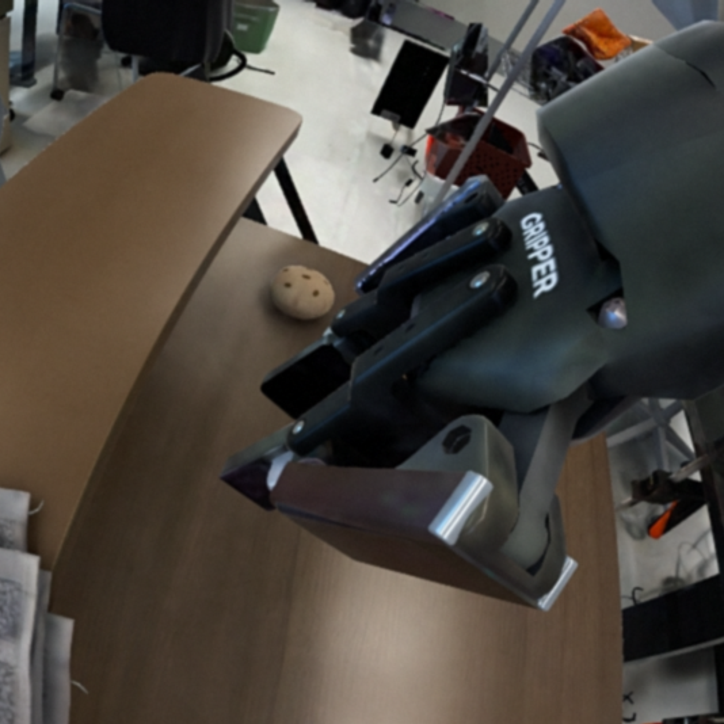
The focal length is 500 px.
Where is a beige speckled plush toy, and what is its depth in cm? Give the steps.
Position in the image: (298, 294)
Endpoints: (271, 282), (333, 303)
Apparent size = √((333 − 271)² + (303 − 282)²) = 65 px
True size ≈ 5.5 cm
Distance from the camera = focal length × true size ÷ apparent size = 500 × 5.5 ÷ 65 = 42.3 cm
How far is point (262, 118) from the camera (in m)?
0.340
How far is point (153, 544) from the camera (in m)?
0.273
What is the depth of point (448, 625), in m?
0.322
